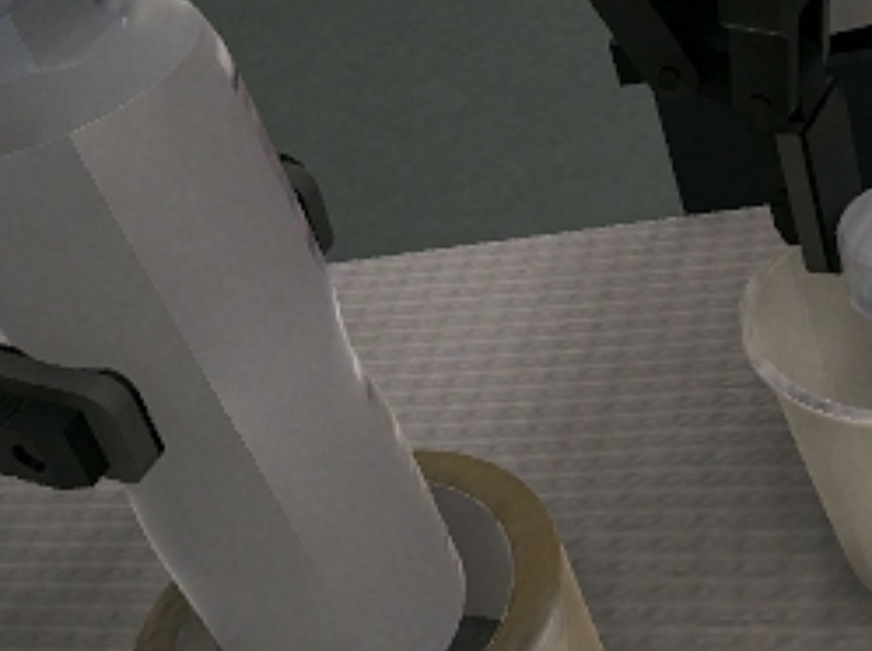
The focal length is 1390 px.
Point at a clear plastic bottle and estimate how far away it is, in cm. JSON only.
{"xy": [166, 152], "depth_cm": 21.5}
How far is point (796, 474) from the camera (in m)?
0.377
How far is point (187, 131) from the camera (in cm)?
21.9
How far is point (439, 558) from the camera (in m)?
0.295
